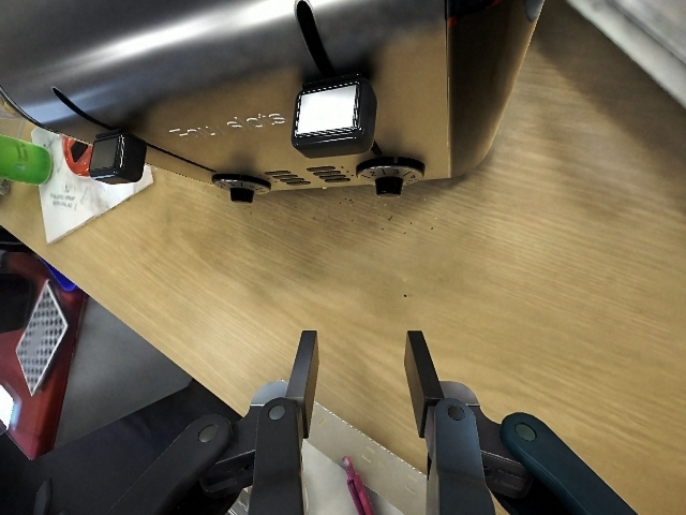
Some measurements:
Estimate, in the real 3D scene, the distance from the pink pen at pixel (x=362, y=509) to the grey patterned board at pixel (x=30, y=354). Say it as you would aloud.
One hundred fourteen centimetres
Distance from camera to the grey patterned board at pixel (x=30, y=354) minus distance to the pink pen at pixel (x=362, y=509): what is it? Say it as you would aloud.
Sixty-four centimetres
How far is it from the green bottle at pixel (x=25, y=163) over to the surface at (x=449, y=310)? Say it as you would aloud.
Sixty-seven centimetres
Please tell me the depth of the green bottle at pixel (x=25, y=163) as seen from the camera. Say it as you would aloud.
Forty-five centimetres
